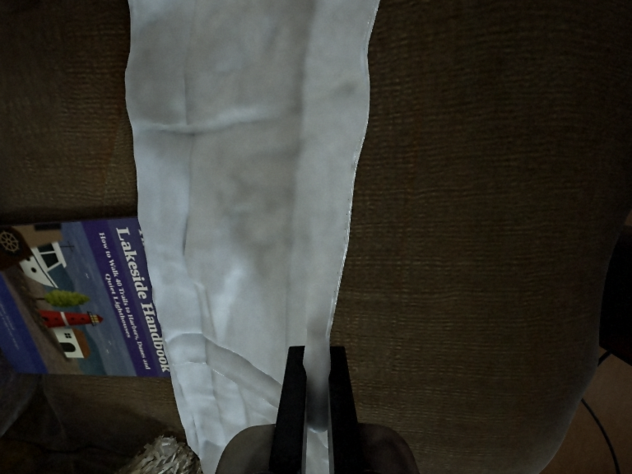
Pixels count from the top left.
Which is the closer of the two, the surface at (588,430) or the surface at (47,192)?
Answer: The surface at (47,192)
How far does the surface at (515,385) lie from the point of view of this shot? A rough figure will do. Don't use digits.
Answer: Eighteen centimetres
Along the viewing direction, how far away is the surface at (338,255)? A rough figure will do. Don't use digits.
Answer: Eight centimetres
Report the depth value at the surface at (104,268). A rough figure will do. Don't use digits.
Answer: Nineteen centimetres
